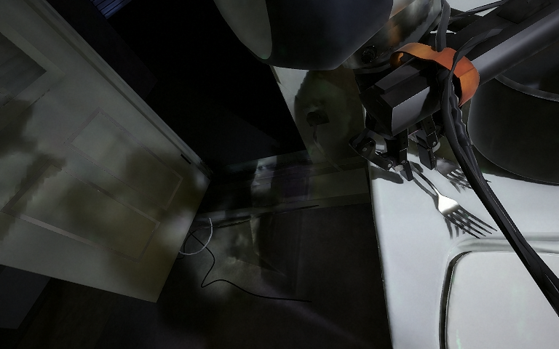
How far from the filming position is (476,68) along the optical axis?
5.79 inches

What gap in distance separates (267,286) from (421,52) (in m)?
1.305

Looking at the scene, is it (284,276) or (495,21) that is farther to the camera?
(284,276)

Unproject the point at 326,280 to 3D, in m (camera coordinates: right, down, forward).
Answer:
(0.233, 0.525, 1.164)

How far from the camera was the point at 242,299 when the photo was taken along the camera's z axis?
4.171 ft

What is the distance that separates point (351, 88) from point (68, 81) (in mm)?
1143

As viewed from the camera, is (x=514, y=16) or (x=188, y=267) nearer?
(x=514, y=16)

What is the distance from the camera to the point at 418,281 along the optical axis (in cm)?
29.0

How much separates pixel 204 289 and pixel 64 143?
1.013 metres

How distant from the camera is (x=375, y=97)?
0.546ft

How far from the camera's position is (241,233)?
153.1 cm

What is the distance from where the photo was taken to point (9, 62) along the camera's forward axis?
78.9cm

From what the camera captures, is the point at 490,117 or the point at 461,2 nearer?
the point at 490,117

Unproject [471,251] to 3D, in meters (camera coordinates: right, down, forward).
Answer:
(0.227, 0.092, 0.278)

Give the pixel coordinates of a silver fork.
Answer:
(452, 205)

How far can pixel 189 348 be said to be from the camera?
1.224 m

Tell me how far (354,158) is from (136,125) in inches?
45.41

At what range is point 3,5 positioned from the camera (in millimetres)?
785
